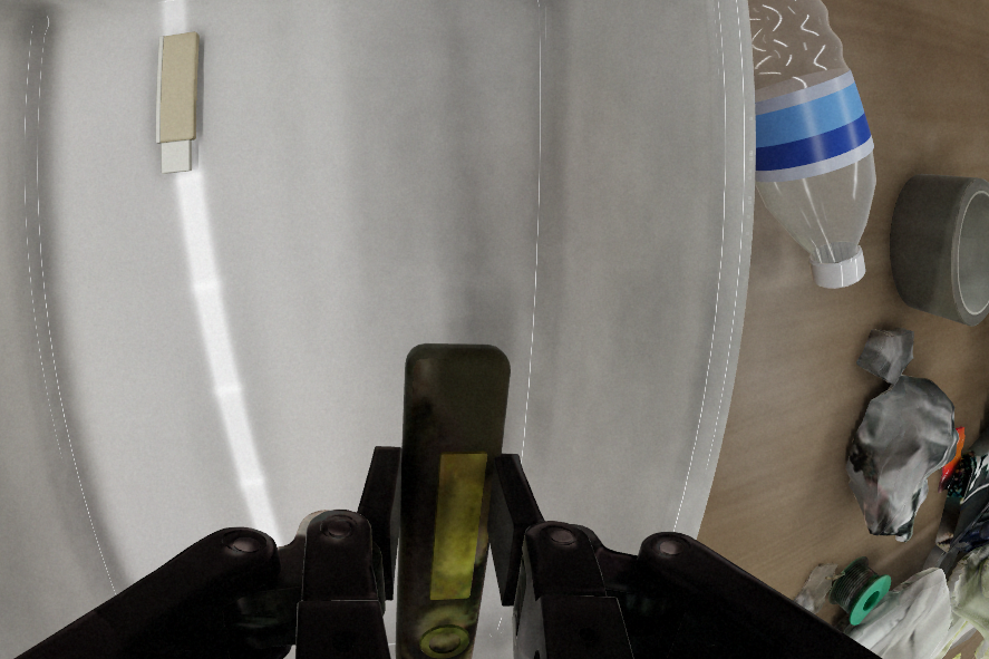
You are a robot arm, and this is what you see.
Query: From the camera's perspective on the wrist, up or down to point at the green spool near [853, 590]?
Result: down
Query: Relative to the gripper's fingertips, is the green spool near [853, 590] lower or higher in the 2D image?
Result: Lower
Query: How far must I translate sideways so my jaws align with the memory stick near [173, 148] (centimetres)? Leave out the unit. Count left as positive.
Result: 10.0
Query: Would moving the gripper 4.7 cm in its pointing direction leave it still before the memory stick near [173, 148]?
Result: Yep
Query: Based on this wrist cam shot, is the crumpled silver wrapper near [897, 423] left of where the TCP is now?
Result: Nope
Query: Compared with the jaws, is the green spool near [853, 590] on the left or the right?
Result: right
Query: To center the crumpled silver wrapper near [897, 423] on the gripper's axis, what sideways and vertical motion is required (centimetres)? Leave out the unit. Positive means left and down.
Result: [-27.2, 2.9]
